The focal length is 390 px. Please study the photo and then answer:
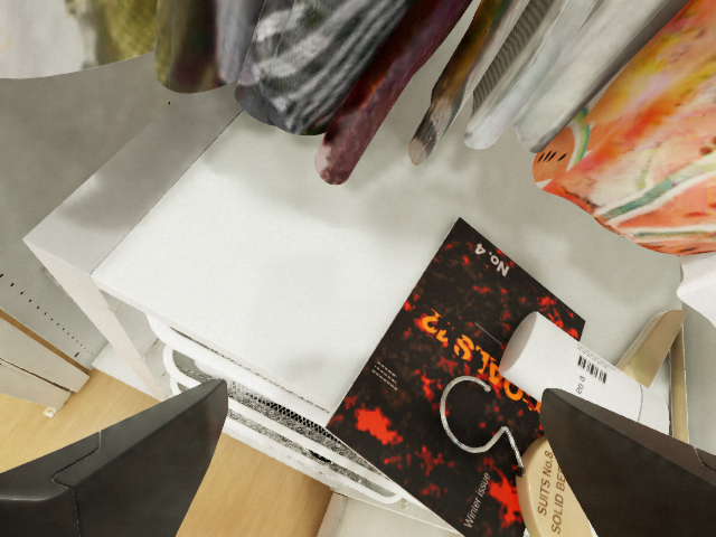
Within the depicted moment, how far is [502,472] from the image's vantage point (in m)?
0.255

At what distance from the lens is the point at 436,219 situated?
0.327 metres

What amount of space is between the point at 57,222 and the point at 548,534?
1.120 feet

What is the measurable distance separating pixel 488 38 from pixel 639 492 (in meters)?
0.169

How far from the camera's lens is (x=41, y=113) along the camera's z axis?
388 mm

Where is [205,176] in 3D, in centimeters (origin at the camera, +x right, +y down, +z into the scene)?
(-10.3, -6.3, 26.5)

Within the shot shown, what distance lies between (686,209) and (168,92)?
633mm

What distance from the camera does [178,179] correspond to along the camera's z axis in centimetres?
25.7

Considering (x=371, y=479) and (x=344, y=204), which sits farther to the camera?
(x=371, y=479)

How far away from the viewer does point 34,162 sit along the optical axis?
1.355 feet

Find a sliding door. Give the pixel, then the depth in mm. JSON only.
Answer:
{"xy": [31, 355], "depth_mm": 610}

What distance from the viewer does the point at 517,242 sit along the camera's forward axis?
352 millimetres

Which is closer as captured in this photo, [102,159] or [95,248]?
[95,248]

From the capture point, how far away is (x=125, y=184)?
0.797ft

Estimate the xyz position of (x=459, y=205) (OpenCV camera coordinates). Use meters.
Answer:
(0.089, -0.055, 0.343)

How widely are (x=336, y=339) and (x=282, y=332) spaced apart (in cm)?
3.5

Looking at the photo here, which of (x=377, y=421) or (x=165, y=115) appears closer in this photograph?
(x=377, y=421)

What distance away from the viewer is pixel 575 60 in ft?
0.586

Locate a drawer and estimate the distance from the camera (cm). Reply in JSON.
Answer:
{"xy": [310, 443], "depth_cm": 46.4}

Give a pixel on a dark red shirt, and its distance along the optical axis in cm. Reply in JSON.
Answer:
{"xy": [430, 19], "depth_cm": 12.0}
